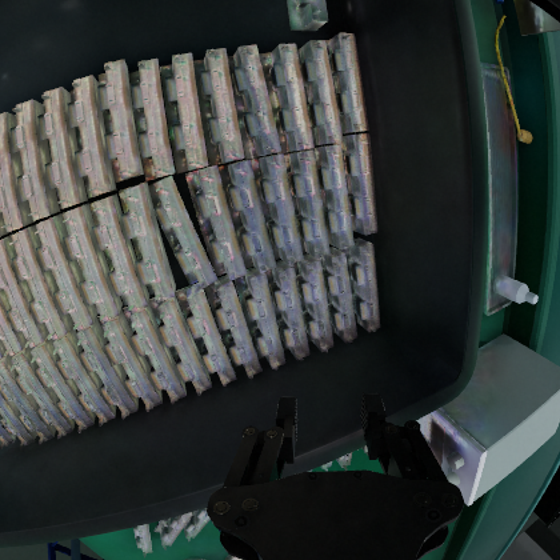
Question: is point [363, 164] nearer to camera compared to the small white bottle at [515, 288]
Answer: Yes

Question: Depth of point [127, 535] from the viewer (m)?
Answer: Approximately 0.374 m

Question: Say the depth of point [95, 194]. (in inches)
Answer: Approximately 8.5 in

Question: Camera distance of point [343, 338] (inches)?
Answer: Approximately 12.6 in

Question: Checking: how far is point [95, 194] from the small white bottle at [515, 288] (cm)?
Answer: Approximately 49.0 cm

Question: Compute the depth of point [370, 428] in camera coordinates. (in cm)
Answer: Approximately 13.9 cm

